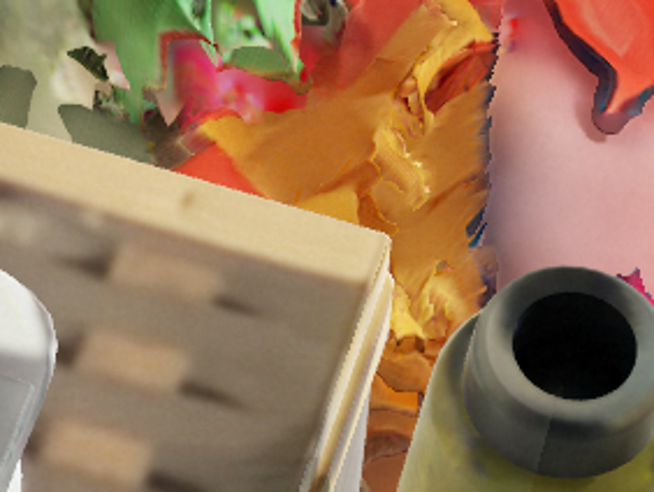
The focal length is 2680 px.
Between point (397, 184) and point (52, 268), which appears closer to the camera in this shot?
point (52, 268)

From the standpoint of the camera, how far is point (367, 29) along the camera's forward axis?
0.816m

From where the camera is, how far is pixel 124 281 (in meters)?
0.609

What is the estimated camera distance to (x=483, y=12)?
32.01 inches

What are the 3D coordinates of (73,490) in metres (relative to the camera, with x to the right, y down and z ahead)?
(-0.055, 0.053, 0.581)

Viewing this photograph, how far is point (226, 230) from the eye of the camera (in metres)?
0.618

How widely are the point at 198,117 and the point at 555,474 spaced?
10.93 inches

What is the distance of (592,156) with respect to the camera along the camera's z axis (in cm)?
77.3

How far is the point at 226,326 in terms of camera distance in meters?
0.604

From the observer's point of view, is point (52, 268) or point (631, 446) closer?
point (631, 446)

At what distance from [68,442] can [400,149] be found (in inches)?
8.50

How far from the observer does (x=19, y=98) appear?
77.5cm

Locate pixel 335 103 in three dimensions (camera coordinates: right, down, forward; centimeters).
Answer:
(0.2, -4.2, 78.9)

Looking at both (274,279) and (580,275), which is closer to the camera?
(580,275)

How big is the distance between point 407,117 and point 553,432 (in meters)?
0.261

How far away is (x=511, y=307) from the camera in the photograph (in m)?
0.544

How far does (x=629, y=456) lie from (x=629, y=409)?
0.016 m
